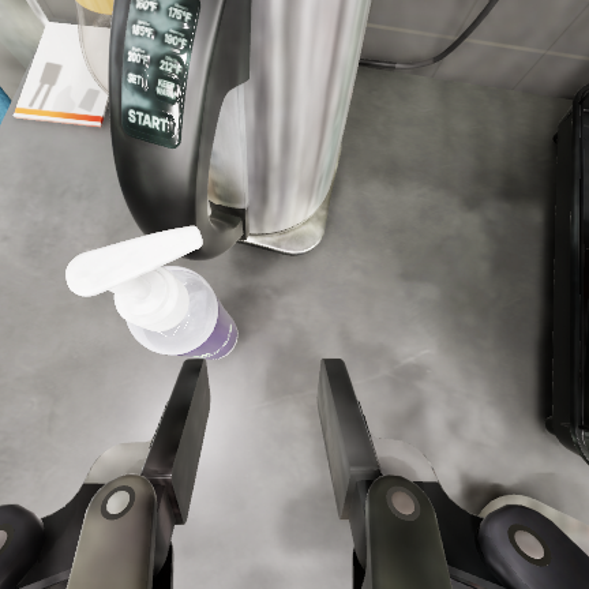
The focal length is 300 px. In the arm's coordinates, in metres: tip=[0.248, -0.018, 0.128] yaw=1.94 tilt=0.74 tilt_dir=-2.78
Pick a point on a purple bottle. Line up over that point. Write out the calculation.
Purple bottle: at (207, 331)
Spot straight below the gripper: (265, 370)
Error right in the picture ≈ -0.030 m
Error up in the picture ≈ 0.021 m
Picture right, in the arm's axes = (cos(yaw), sin(yaw)) = (cos(1.94), sin(1.94)) = (-0.361, 0.933)
Picture up, in the arm's axes = (-sin(yaw), cos(yaw)) = (-0.933, -0.361)
Move = error right * picture right + error up * picture up = -0.030 * (-0.361, 0.933) + 0.021 * (-0.933, -0.361) = (-0.009, -0.036) m
New position = tip + move = (0.248, -0.018) + (-0.009, -0.036) = (0.239, -0.054) m
Length of the move = sqrt((-0.009)^2 + (-0.036)^2) = 0.037 m
Lined up to begin with (within 0.02 m)? 0.037 >= 0.02, so no
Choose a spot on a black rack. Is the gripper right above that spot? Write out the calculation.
Black rack: at (573, 442)
Spot straight below the gripper: (265, 370)
Error right in the picture ≈ 0.245 m
Error up in the picture ≈ -0.055 m
Picture right, in the arm's axes = (cos(yaw), sin(yaw)) = (cos(1.94), sin(1.94)) = (-0.361, 0.933)
Picture up, in the arm's axes = (-sin(yaw), cos(yaw)) = (-0.933, -0.361)
Move = error right * picture right + error up * picture up = 0.245 * (-0.361, 0.933) + (-0.055) * (-0.933, -0.361) = (-0.037, 0.248) m
New position = tip + move = (0.248, -0.018) + (-0.037, 0.248) = (0.211, 0.230) m
Length of the move = sqrt((-0.037)^2 + 0.248^2) = 0.251 m
Lined up (within 0.02 m)? 0.251 >= 0.02, so no
